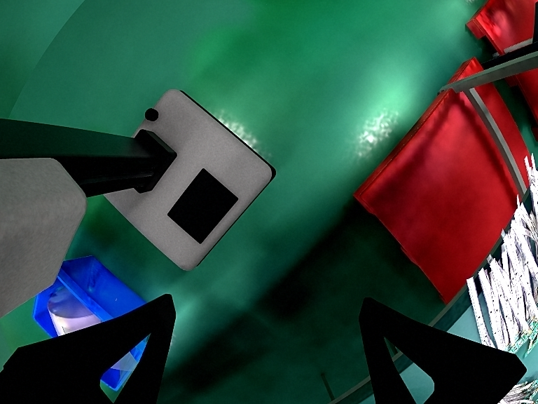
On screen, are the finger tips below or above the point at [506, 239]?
Below
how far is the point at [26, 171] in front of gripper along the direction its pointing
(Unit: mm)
80 millimetres
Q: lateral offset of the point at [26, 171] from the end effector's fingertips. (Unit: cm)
Left by 23.7 centimetres
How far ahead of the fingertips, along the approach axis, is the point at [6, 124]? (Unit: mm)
146 millimetres
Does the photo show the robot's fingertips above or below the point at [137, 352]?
Above
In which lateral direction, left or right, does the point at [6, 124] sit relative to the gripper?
Left
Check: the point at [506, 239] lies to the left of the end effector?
Nope
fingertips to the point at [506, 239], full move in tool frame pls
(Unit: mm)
Right by 267 millimetres, down by 20 millimetres, forward by 83 millimetres
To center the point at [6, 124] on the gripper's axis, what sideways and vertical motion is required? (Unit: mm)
Left by 373 millimetres, up by 120 millimetres
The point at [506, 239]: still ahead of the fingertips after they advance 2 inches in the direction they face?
Yep
